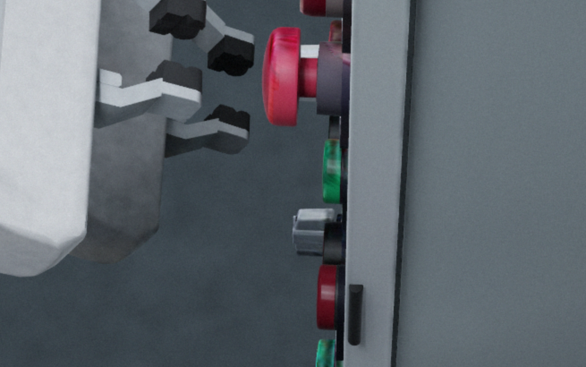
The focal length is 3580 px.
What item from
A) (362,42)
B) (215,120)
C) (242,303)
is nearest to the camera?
(362,42)

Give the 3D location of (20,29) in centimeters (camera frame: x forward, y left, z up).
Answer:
(131.7, 10.1, 5.7)

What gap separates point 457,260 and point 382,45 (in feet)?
0.558

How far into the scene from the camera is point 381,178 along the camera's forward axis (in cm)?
121.8

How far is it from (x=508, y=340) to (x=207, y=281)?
1.587m

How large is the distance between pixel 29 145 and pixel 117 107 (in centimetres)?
4.7

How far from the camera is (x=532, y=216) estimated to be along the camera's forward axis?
4.101 ft

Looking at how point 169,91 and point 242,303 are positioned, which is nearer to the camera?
point 169,91

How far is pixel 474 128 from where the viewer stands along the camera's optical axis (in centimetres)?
119.4

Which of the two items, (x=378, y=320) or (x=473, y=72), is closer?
(x=473, y=72)

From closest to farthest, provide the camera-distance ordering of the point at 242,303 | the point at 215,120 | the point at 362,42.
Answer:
the point at 362,42 → the point at 215,120 → the point at 242,303

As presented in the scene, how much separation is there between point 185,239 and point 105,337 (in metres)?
0.109

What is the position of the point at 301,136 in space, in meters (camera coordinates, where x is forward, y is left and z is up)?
(2.984, -0.007, 0.039)

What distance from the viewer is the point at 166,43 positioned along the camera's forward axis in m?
1.658

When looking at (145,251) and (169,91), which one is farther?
(145,251)

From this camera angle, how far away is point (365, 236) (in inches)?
49.58

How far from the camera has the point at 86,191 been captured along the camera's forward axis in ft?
4.279

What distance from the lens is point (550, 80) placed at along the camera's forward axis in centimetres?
116.2

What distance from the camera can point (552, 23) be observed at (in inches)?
44.43

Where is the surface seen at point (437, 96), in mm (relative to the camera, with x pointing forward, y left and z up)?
(1175, -48, 29)

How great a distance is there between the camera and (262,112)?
2994mm

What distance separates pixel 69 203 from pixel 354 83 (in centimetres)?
17.7

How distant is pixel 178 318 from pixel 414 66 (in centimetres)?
176.2
